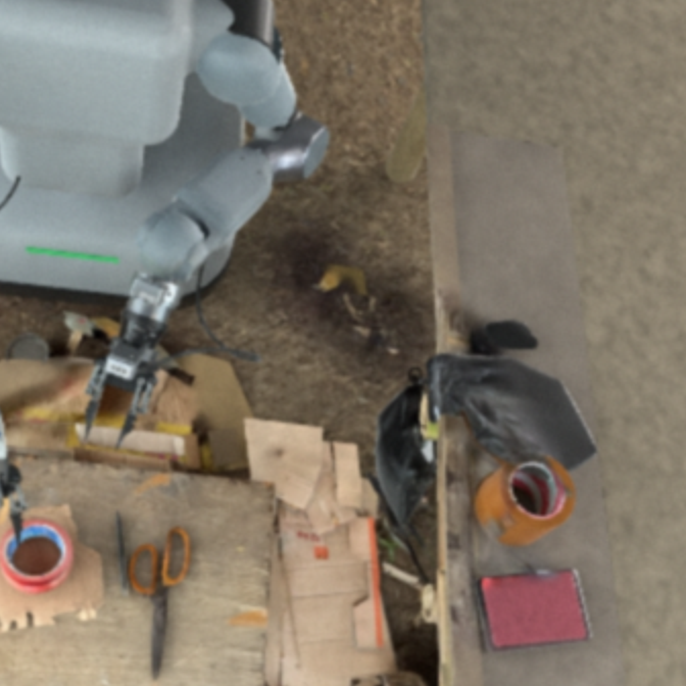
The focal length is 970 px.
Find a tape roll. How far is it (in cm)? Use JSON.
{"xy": [521, 531], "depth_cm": 123.6}
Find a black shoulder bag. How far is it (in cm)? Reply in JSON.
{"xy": [407, 478], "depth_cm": 149.1}
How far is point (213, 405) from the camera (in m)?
1.892
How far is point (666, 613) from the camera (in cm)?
129.4
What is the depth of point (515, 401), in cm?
130.5
